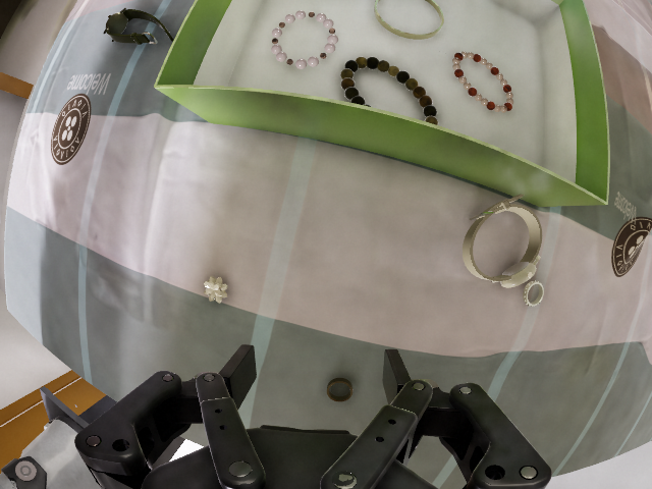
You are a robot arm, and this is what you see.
### Based on this photo, what's the distance between the dark bead bracelet at (370, 63) and the beige watch at (523, 267)?
18.3 centimeters

### the depth at the black strap watch at (119, 25)?
18.0 centimeters

### closer one? point (169, 440) / the pale pink bead bracelet at (281, 55)
point (169, 440)

### Where along the depth axis is the beige watch at (523, 267), counting from the camera?
16.5 centimeters

### How far from the camera would you say the dark bead bracelet at (370, 63) is?
17.5 centimeters

### What's the distance between point (362, 140) and the black strap watch at (119, 25)?
30.1 centimeters

